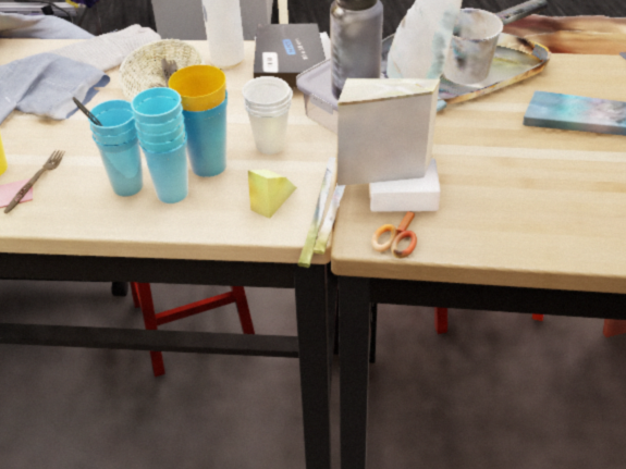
I'm curious how wide the blue cup at (x=150, y=109) is. Report lengths in m. Answer: 0.08 meters
